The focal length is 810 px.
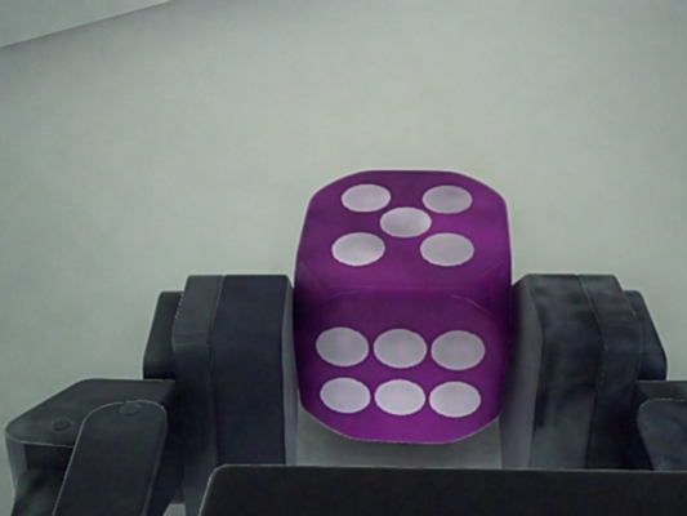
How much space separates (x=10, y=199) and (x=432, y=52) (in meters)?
0.136

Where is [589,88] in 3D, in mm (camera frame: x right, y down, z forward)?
(74, -51, 244)

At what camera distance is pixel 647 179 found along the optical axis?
21.2cm

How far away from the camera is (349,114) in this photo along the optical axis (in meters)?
0.242

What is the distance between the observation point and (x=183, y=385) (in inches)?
4.55

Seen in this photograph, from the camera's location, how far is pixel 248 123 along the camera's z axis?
0.792ft

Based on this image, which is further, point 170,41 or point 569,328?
point 170,41

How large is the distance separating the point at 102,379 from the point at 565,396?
66 millimetres

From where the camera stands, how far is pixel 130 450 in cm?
9.6

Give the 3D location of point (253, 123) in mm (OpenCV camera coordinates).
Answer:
(-27, -40, 241)

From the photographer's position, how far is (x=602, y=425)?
116 mm

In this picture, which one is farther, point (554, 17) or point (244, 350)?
point (554, 17)

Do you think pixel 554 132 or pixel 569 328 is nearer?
pixel 569 328

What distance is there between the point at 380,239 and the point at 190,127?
12.3 cm

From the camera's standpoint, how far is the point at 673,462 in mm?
92

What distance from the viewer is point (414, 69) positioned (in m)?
0.258

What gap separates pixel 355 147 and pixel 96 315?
0.085m
